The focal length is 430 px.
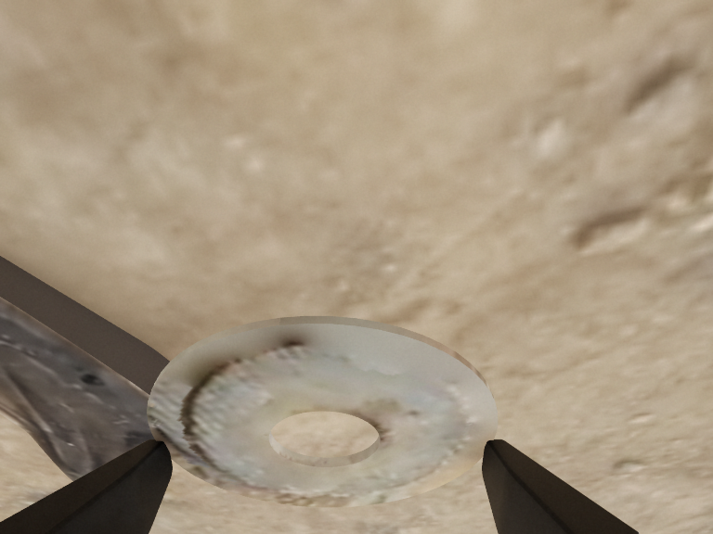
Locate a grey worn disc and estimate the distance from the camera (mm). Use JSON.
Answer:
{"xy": [205, 417], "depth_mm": 91}

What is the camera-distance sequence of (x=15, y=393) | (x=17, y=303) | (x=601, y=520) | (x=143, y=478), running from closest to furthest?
1. (x=601, y=520)
2. (x=143, y=478)
3. (x=17, y=303)
4. (x=15, y=393)

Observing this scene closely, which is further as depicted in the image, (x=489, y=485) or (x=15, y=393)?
(x=15, y=393)

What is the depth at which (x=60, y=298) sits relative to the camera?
0.12m

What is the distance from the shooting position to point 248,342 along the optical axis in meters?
0.07

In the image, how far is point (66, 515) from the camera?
0.07 metres

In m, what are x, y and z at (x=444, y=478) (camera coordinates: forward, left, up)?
(0.110, -0.023, -0.055)

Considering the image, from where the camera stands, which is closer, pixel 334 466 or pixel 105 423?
pixel 334 466

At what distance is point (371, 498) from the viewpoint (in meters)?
0.12

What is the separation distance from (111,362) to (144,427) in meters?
0.03

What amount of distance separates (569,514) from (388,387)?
3.6 centimetres

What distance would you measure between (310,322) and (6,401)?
137 mm

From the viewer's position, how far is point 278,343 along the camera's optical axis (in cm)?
7.5

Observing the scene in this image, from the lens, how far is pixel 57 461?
16.9 centimetres

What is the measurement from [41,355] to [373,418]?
0.10m

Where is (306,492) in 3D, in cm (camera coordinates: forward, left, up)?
(11.5, 1.3, -6.1)

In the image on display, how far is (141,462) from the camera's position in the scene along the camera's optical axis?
8.7 centimetres

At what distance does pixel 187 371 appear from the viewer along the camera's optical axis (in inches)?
3.16
